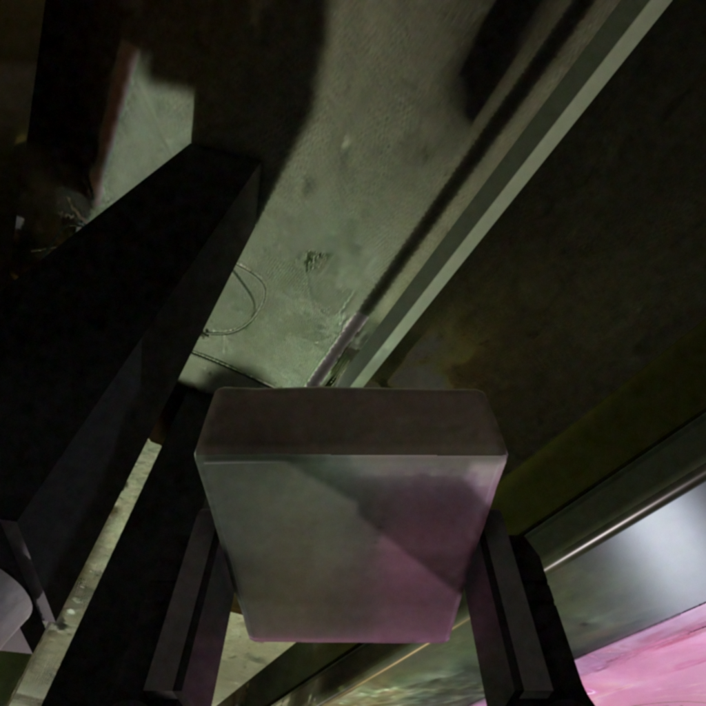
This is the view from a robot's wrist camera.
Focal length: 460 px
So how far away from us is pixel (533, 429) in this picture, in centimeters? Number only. 135.4
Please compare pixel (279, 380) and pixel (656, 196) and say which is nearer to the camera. pixel (656, 196)
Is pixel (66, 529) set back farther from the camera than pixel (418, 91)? No
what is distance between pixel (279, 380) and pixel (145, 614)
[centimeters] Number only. 118.2
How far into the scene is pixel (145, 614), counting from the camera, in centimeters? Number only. 9.1
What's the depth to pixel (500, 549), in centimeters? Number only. 9.8
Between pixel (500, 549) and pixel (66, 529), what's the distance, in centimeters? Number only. 35.8
